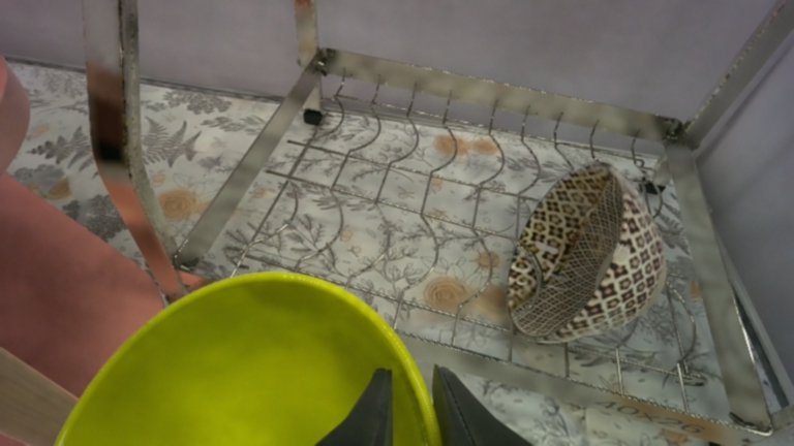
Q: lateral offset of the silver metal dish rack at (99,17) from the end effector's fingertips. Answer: 13.2 centimeters left
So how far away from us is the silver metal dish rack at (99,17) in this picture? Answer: 17.5 centimeters
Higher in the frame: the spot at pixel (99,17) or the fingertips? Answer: the spot at pixel (99,17)
